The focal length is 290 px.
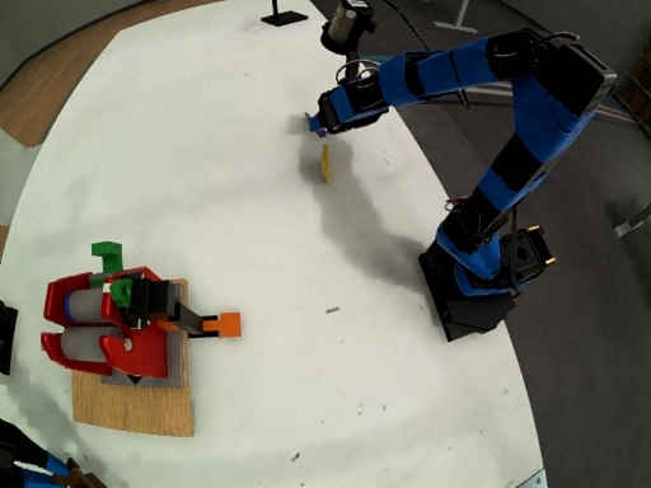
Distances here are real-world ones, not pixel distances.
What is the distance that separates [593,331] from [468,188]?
1.03m

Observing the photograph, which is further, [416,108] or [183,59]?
[416,108]

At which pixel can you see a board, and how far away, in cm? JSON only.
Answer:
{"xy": [116, 411], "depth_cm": 19.0}

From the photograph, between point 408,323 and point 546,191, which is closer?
point 408,323

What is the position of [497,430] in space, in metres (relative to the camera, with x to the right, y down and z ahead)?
(0.182, 0.196, 0.223)

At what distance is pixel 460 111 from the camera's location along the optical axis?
1661 millimetres

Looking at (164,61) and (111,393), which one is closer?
(111,393)

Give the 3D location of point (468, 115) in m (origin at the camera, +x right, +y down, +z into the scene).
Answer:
(0.960, -0.866, 1.650)

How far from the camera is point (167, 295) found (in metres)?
0.18

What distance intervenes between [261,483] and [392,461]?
124mm

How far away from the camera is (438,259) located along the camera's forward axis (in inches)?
10.42

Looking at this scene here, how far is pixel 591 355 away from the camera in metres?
0.93

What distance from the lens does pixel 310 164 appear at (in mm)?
369

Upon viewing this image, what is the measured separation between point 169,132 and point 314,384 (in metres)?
0.42

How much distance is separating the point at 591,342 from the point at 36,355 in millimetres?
1904

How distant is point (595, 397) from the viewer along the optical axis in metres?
0.83

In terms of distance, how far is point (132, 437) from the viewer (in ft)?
0.67

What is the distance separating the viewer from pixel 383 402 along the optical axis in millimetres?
241
